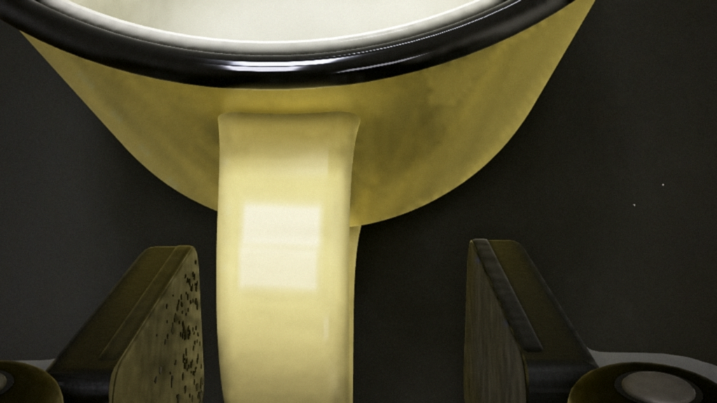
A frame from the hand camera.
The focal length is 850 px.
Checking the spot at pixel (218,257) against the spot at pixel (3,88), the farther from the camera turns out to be the spot at pixel (3,88).
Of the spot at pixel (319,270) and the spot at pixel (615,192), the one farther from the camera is the spot at pixel (615,192).
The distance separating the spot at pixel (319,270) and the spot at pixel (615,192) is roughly 10 centimetres.
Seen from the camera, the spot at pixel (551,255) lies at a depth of 16 centimetres.
